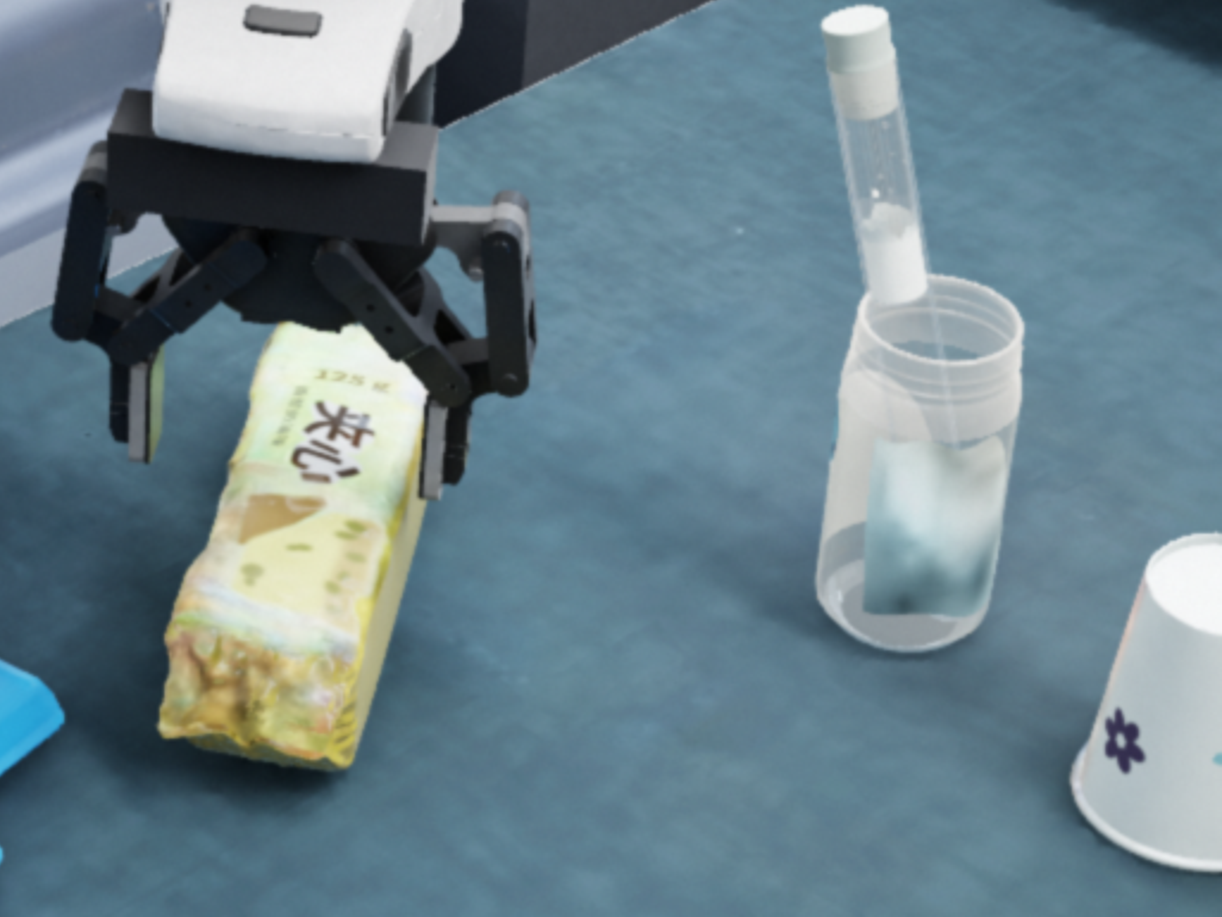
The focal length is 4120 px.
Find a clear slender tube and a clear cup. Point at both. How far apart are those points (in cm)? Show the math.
Clear slender tube: at (889, 156), depth ≈ 125.6 cm
Clear cup: at (901, 408), depth ≈ 127.6 cm
Offset in the image plane ≈ 7.7 cm
Depth offset = 127.6 - 125.6 = 2.0 cm
Total distance = sqrt(offset in the image plane^2 + depth offset^2) = sqrt(7.7^2 + 2.0^2) = 8.0 cm
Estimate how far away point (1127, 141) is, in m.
1.618
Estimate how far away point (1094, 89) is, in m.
1.651
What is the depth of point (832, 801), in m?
1.266
